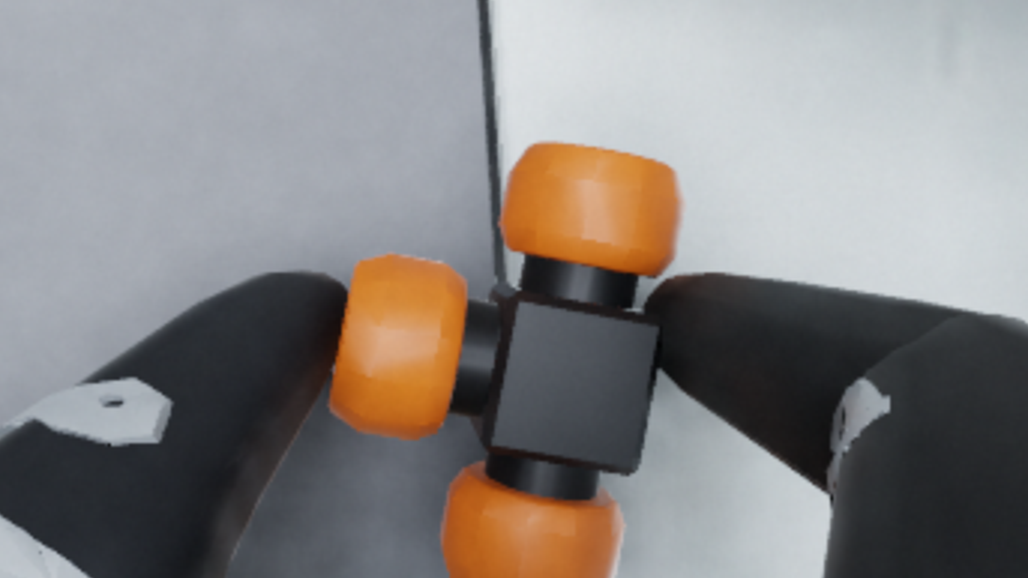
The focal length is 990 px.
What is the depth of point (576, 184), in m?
0.094
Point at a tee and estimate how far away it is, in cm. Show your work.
Position in the image: (561, 417)
Endpoints: (341, 339), (653, 399)
Span in the image = √((653 - 341)² + (399 - 339)²) = 318 px
Real span ≈ 3.1 cm
Depth = focal length · real span / span in the image = 990 · 3.1 / 318 = 9.7 cm
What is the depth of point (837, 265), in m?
0.130
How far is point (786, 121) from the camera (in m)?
0.129
